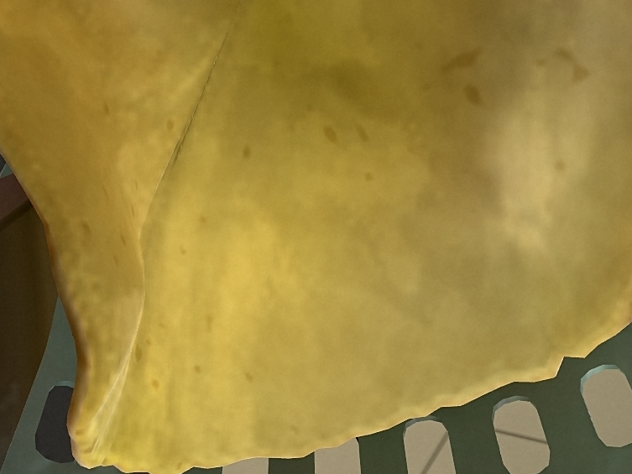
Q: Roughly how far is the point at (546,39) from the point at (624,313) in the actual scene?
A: 3.3 centimeters.
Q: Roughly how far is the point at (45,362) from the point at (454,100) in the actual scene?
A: 11.7 centimeters.
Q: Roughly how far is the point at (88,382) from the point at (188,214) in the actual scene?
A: 3.6 centimeters.
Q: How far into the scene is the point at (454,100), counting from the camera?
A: 11.8 centimeters.
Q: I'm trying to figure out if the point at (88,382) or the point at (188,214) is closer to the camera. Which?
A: The point at (88,382).
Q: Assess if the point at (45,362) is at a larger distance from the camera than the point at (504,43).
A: Yes.
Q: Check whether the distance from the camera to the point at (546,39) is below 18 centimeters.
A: Yes.
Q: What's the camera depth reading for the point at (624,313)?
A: 10.9 centimeters.
